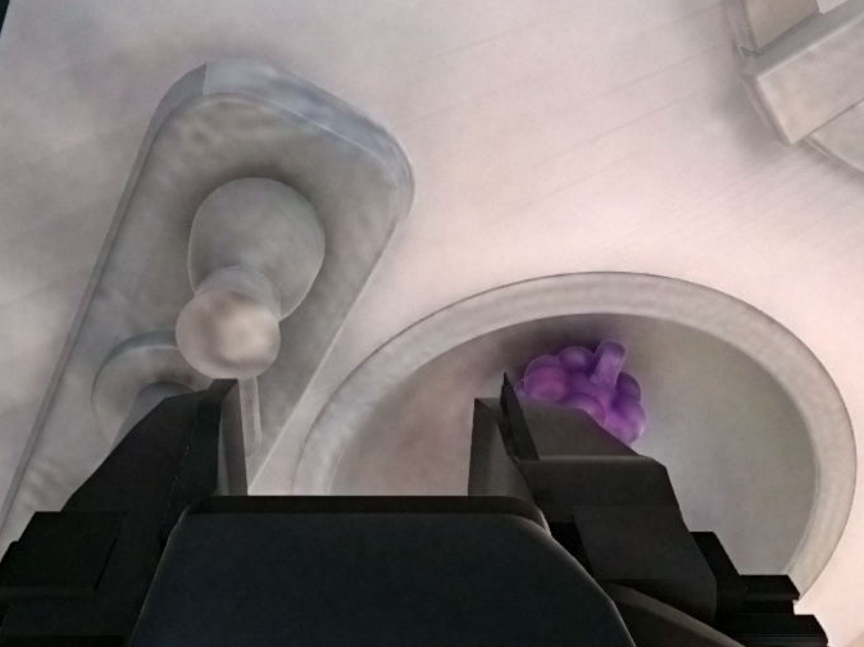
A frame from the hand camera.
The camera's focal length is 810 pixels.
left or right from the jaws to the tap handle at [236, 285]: left
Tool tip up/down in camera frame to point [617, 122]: up
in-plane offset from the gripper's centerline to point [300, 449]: left: 0.017m, down: 0.056m
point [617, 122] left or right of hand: right
